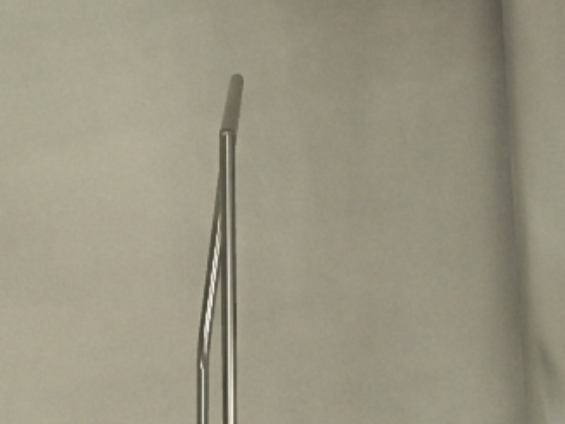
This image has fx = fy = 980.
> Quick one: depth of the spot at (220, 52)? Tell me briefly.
The distance between the lens and the spot at (220, 52) is 11.5 centimetres.
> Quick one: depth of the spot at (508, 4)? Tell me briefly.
The distance between the lens and the spot at (508, 4) is 11.6 centimetres.
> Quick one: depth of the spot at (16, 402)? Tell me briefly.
The distance between the lens and the spot at (16, 402) is 13.6 centimetres.
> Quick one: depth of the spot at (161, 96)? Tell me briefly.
The distance between the lens and the spot at (161, 96) is 11.7 centimetres.
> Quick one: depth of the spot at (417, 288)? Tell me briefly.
The distance between the lens and the spot at (417, 288) is 13.6 centimetres.
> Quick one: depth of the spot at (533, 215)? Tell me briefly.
The distance between the lens and the spot at (533, 215) is 12.6 centimetres.
